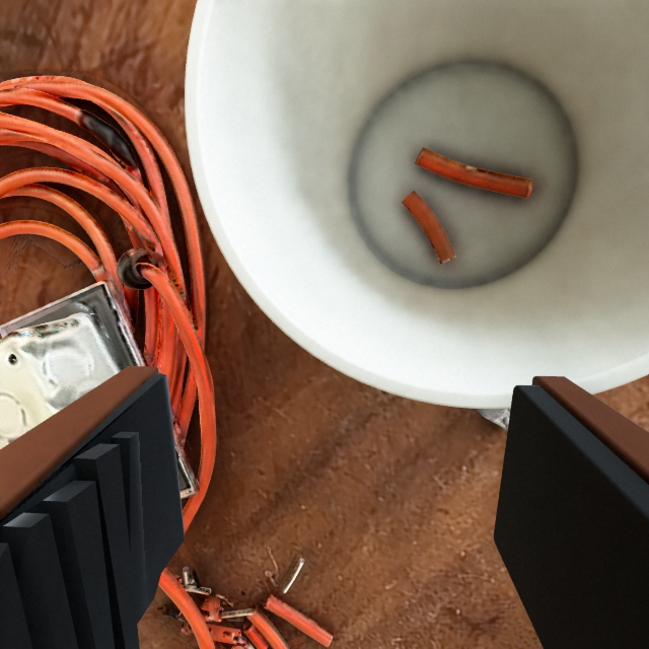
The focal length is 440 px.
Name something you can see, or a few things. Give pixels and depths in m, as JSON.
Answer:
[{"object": "orange sheath", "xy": [272, 605], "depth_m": 0.259}]

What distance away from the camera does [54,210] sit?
0.852 feet

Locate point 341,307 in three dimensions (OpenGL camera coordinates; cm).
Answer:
(0.5, 0.5, -13.3)

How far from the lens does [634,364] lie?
91 millimetres

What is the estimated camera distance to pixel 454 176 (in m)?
0.19

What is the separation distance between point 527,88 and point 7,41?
280 mm

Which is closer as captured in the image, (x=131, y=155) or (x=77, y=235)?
(x=131, y=155)

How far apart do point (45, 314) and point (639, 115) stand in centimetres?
28.4

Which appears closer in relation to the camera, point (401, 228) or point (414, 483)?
point (401, 228)

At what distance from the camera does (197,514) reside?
10.64 inches

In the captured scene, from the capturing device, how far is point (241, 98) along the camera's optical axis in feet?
0.40

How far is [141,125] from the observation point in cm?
22.6

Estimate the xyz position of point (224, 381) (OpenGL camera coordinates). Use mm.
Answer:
(-57, -33, -251)

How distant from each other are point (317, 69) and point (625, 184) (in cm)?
11.1

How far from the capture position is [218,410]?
0.835 feet

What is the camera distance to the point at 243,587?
0.27 meters

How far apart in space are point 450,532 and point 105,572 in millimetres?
228

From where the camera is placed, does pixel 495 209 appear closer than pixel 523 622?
Yes
